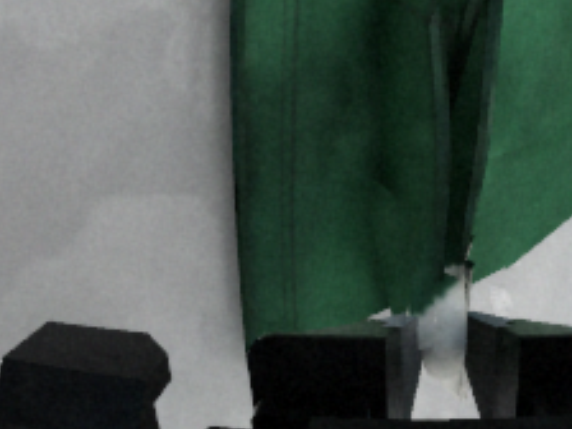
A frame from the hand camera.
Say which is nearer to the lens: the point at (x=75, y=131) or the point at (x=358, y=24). the point at (x=75, y=131)
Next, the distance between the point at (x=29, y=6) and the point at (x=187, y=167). approx. 7.0 centimeters
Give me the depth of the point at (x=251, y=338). approx. 22.3 centimeters
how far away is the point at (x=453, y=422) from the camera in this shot approx. 9.1 centimeters
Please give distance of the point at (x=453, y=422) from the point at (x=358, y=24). approx. 13.6 centimeters
